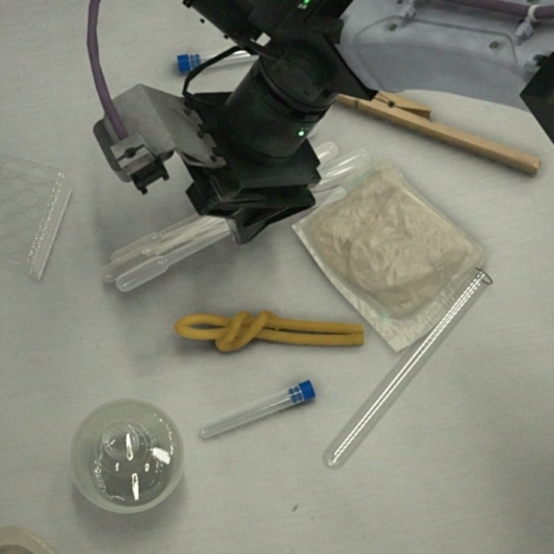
Input: dist the blue capped test tube at column 214, row 426 to the wooden test tube clamp at column 393, row 108 (m)? Roughly is fine. Just the number.
Output: 0.3
Input: i need the depth for the clear tube at column 474, row 283
(Unit: m) Roughly is fine. Just the number.
Output: 1.4
Input: camera to the point at column 320, row 319 distance pls
(Unit: m) Roughly is fine. Just the number.
Output: 1.4
Input: The clear plastic labware at column 199, row 230 is how far from the camera (m)? Roughly is fine. Just the number.
Output: 1.4
Input: Is the gap between the camera and the point at column 28, row 420 smaller than 2 m?
Output: Yes
